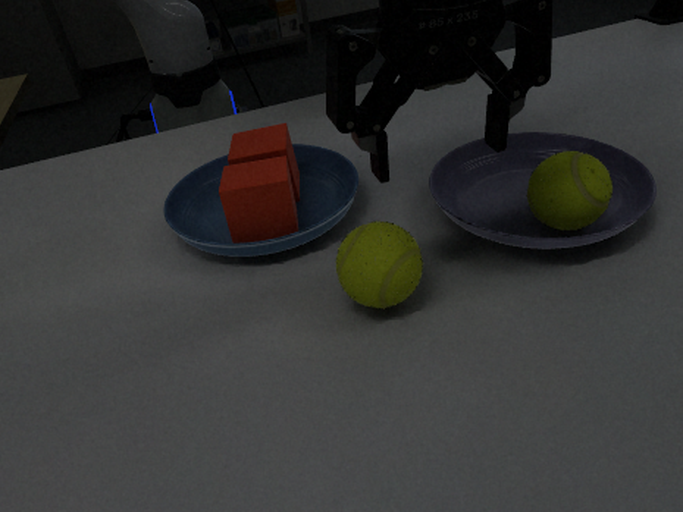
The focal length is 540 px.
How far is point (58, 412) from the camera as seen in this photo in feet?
1.262

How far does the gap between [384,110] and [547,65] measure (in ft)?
0.383

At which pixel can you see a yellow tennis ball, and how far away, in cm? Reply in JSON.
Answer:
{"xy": [391, 273], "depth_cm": 39.4}

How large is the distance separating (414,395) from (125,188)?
0.462m

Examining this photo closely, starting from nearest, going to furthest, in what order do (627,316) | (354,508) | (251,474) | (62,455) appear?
1. (354,508)
2. (251,474)
3. (62,455)
4. (627,316)

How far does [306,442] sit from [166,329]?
169 millimetres

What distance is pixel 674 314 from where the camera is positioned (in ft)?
1.296

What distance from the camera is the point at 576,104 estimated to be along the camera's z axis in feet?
2.302

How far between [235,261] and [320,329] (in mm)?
130

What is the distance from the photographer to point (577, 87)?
0.746m

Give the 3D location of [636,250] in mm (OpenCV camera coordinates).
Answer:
(249, -5, 458)

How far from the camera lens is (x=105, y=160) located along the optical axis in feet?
2.391

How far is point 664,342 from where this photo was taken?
37.5 cm

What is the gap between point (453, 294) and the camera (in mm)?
439

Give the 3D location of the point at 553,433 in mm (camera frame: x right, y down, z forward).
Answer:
(129, 109, 328)

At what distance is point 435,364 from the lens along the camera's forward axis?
1.253 ft

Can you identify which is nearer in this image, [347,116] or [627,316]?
[347,116]

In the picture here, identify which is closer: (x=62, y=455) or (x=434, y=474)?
(x=434, y=474)
